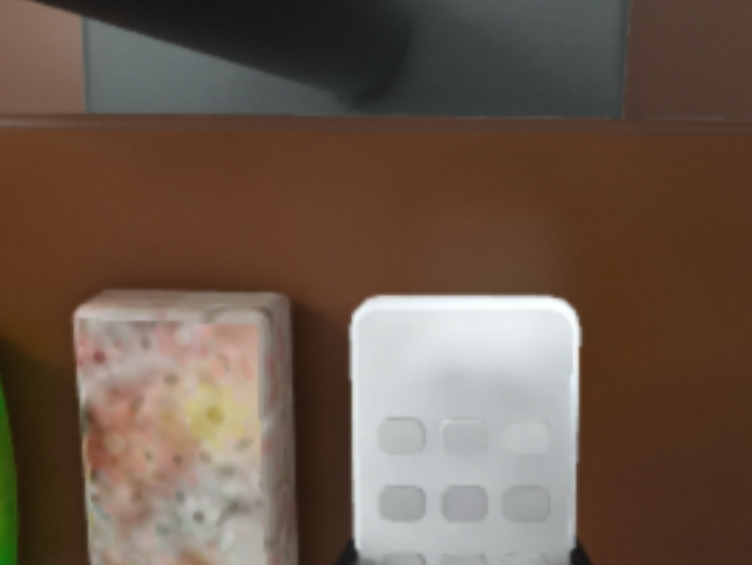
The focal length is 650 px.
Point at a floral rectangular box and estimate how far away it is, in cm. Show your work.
Position in the image: (154, 484)
Edges: (85, 486), (294, 480)
Size in pixels = sqrt((294 - 85)^2 + (486 - 480)^2) = 209 px
True size ≈ 5.3 cm
Depth = focal length * true size / size in pixels = 650 * 5.3 / 209 = 16.5 cm
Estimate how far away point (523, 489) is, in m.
0.123
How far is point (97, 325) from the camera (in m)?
0.163
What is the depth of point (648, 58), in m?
0.894
